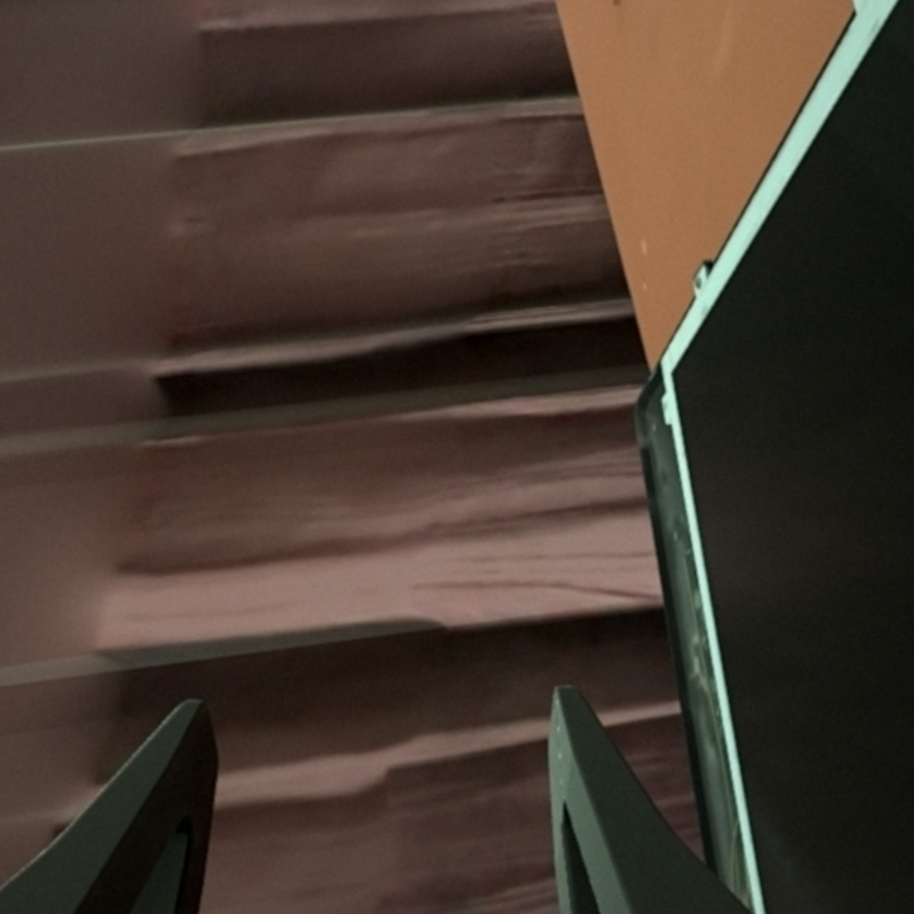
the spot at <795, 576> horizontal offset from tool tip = 11.8 centimetres to the right
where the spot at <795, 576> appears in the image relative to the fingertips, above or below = above
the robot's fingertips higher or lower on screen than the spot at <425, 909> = higher
